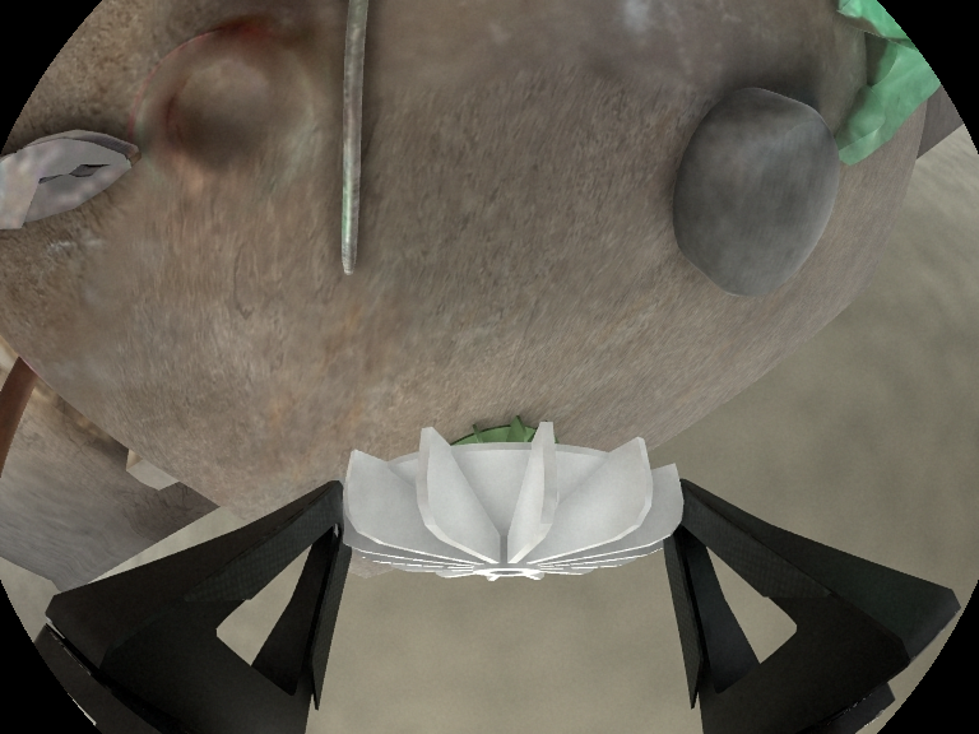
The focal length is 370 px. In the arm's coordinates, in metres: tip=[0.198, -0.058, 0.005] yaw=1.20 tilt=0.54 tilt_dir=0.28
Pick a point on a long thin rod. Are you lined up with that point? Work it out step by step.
Long thin rod: at (355, 142)
Spot straight below the gripper: (431, 309)
Error right in the image ~ -0.016 m
Error up in the image ~ 0.073 m
Image right, in the arm's axes = (cos(yaw), sin(yaw)) = (cos(1.20), sin(1.20)) = (0.362, 0.932)
Image up, in the arm's axes = (-sin(yaw), cos(yaw)) = (-0.932, 0.362)
Move = error right * image right + error up * image up = -0.016 * (0.362, 0.932) + 0.073 * (-0.932, 0.362) = (-0.074, 0.012) m
Target = tip + move = (0.198, -0.058) + (-0.074, 0.012) = (0.124, -0.046) m
Distance to move = sqrt((-0.074)**2 + 0.012**2) = 0.075 m
Lined up (within 0.02 m)? 0.075 >= 0.02, so no
